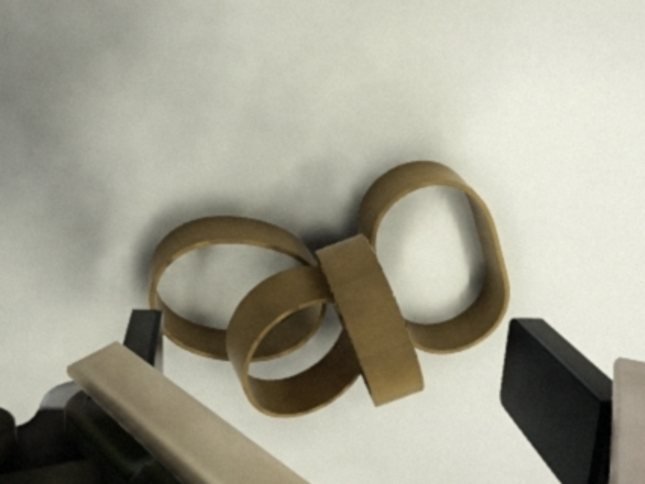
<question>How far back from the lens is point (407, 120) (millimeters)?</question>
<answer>About 182 millimeters</answer>
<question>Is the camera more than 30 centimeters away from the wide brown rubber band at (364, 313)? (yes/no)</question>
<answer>No</answer>
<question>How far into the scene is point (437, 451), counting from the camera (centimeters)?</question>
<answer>About 24.2 centimeters</answer>
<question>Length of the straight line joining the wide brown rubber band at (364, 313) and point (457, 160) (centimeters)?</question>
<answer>About 5.2 centimeters</answer>
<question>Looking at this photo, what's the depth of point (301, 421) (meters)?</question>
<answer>About 0.223 meters</answer>
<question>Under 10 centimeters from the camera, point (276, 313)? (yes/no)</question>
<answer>No</answer>
